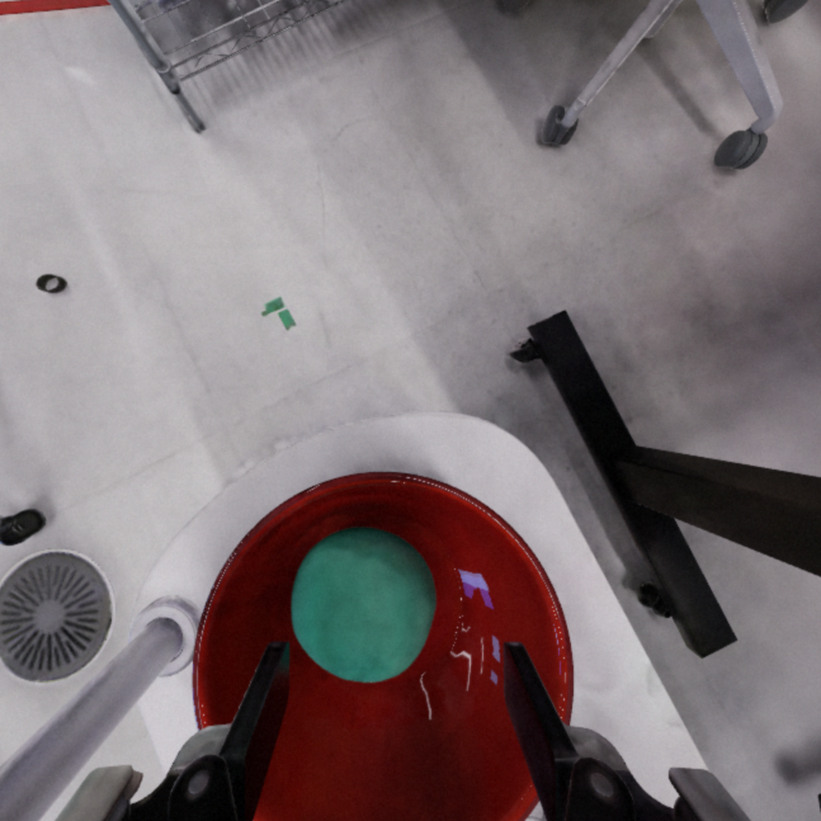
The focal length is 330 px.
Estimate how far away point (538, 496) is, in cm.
21.9
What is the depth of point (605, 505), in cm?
63.3
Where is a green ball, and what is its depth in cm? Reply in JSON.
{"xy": [340, 598], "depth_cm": 13.6}
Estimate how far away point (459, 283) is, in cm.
68.6
